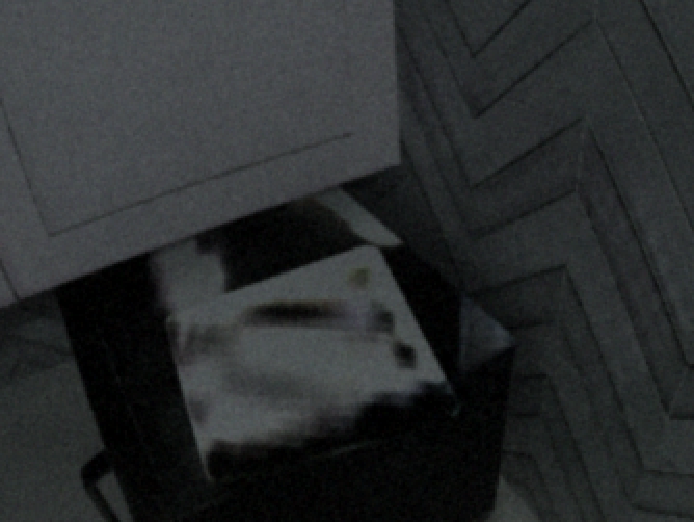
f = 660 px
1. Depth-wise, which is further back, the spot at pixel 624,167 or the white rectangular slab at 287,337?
The white rectangular slab at 287,337
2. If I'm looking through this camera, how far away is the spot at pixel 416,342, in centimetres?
57.2 centimeters
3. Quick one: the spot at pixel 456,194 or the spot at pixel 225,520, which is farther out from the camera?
The spot at pixel 456,194
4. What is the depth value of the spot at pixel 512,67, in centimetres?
54.2 centimeters
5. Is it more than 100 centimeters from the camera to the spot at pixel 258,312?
No
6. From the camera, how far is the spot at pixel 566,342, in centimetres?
61.1 centimeters
